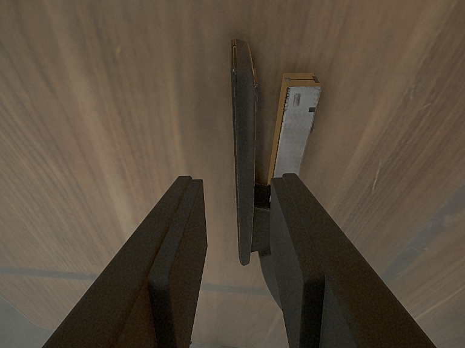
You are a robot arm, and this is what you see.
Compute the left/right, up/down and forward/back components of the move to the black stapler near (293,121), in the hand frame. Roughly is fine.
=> right 3 cm; up 2 cm; forward 7 cm
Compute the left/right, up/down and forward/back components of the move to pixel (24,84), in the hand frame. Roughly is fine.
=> left 12 cm; up 3 cm; forward 9 cm
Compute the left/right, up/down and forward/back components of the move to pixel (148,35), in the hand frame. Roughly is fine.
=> left 5 cm; up 6 cm; forward 8 cm
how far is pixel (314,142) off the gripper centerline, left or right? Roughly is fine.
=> right 5 cm
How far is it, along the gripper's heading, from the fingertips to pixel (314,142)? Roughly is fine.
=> 10 cm
